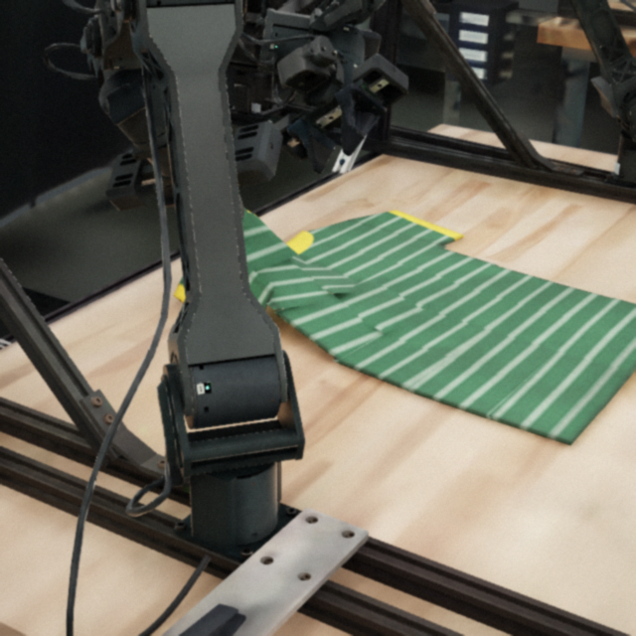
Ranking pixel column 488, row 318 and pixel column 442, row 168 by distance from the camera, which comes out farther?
pixel column 442, row 168
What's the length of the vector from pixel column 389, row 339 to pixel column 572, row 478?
26.4 centimeters
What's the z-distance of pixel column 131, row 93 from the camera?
101.1 centimeters
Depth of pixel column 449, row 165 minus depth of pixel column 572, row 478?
70.4 centimeters
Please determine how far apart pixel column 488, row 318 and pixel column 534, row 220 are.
31.5 centimeters
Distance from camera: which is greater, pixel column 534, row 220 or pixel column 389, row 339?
pixel column 534, row 220
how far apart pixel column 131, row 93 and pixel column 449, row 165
68.9 centimeters
